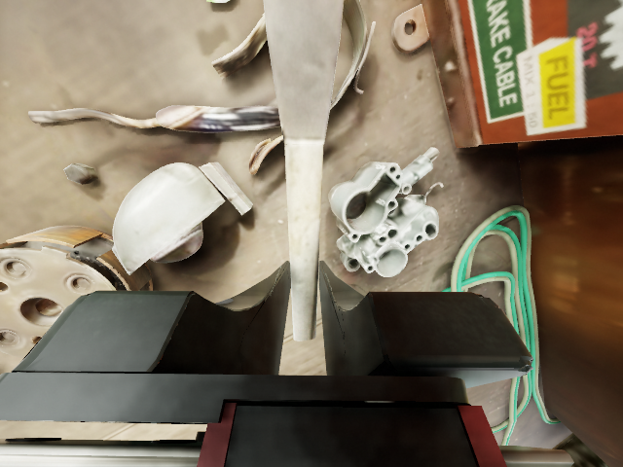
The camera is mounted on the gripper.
Input: Looking at the image, is the green cable at [525, 233] situated on the gripper's left or right?
Output: right
Input: How far sideways must you move the gripper to be aligned with the green cable coil at [512, 280], in centimeters? No need to be exact.
Output: right by 27
Input: Which one is less far from the gripper tips: the curved strap at [348, 10] or the grey rounded cover at [160, 213]?
Output: grey rounded cover
Input: Quick check: fingertips to the green cable coil at [512, 280], along the approach axis, how far, in centimeters? No need to be exact. Digits only.
Output: 6
Input: sideways offset the small bracket at [397, 37] vs gripper
Give it in centimeters. No need to be exact.
Output: right by 7
Input: Report the distance the small bracket at [397, 37] lies ahead of the fingertips along the gripper's heading. Give it in centimeters. No need to be exact. Digits only.
Output: 15
